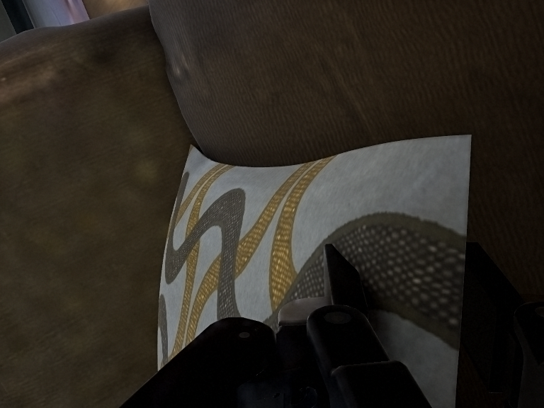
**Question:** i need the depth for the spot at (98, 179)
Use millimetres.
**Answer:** about 539 millimeters

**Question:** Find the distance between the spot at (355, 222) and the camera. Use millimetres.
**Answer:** about 155 millimeters

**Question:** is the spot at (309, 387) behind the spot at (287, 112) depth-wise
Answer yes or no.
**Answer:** no

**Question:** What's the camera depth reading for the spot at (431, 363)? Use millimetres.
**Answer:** about 129 millimeters

